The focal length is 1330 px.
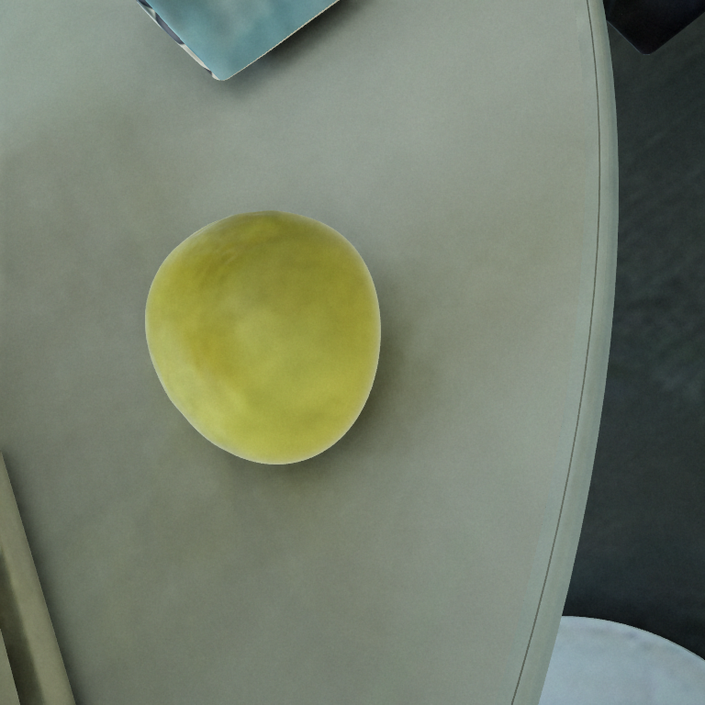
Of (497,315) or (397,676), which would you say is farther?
(497,315)

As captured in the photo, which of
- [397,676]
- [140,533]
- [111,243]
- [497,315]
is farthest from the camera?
[111,243]

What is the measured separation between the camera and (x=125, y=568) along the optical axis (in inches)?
12.84

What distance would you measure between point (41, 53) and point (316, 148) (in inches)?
5.79

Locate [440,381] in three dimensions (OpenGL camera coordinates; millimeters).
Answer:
(20, -7, -306)

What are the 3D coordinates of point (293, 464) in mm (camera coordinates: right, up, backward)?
(-14, -27, -315)

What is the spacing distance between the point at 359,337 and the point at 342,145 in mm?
99

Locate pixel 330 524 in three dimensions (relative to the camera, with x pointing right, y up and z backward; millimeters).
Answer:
(-5, -39, -301)

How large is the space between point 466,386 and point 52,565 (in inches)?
4.69

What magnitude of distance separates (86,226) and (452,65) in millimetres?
123

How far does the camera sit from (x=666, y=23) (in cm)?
46.8

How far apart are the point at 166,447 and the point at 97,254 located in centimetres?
8.1

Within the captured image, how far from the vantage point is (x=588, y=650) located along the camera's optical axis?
1.397 metres

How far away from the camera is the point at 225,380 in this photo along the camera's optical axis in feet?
0.893

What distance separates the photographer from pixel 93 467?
34.9 cm

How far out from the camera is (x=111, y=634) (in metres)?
0.318

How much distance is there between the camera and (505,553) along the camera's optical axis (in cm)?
27.5

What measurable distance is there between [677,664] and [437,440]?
3.706 feet

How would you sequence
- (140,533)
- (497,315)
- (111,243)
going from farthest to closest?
(111,243) → (140,533) → (497,315)

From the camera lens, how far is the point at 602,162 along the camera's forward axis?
313mm

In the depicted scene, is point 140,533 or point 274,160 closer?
point 140,533

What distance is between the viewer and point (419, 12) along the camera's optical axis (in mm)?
373

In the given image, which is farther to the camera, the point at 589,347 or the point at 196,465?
the point at 196,465
